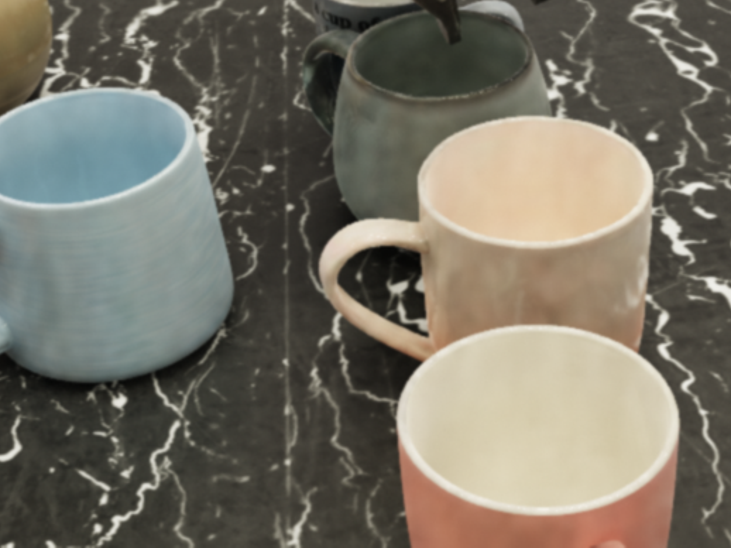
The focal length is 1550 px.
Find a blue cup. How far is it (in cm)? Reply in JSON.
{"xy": [124, 201], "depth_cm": 59.0}
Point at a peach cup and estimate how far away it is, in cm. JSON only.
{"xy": [573, 250], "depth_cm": 54.8}
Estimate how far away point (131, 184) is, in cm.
68.6
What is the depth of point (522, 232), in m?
0.64
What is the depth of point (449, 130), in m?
0.63
